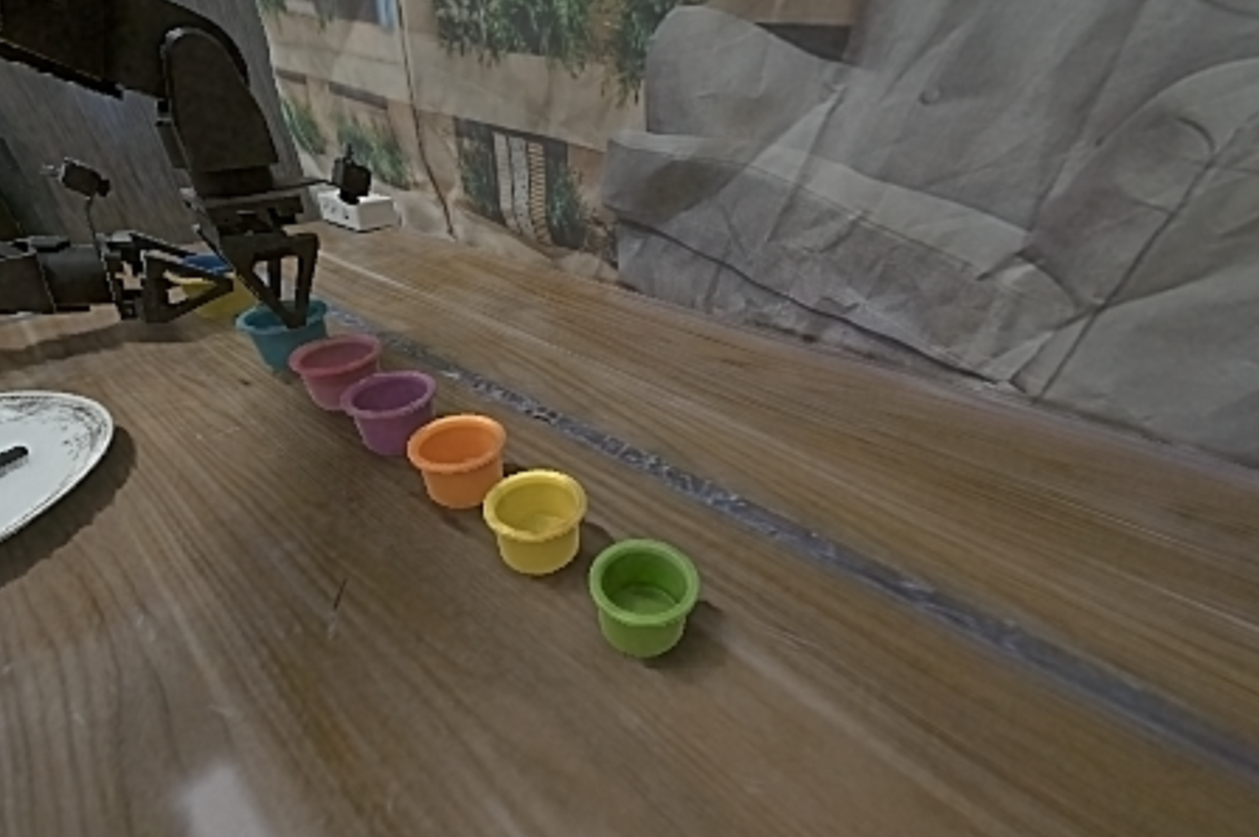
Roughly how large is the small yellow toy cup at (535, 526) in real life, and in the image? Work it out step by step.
True span ≈ 5.7 cm
Endpoints: (535, 471), (535, 572)
Apparent span = 572 − 471 = 101 px
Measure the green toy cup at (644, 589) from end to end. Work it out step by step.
True span ≈ 5.4 cm
Endpoints: (644, 539), (644, 656)
Apparent span = 656 − 539 = 117 px
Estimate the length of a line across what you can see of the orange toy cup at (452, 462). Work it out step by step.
True span ≈ 5.0 cm
Endpoints: (413, 462), (499, 462)
Apparent span = 499 − 413 = 86 px
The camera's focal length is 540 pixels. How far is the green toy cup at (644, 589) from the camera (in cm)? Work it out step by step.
Depth = focal length × true span / apparent span = 540 × 5.4 / 117 = 24.9 cm
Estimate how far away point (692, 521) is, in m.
0.325
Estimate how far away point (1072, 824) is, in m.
0.194
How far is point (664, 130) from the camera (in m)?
0.520
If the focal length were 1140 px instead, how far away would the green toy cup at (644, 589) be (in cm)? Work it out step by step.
Depth = focal length × true span / apparent span = 1140 × 5.4 / 117 = 52.6 cm
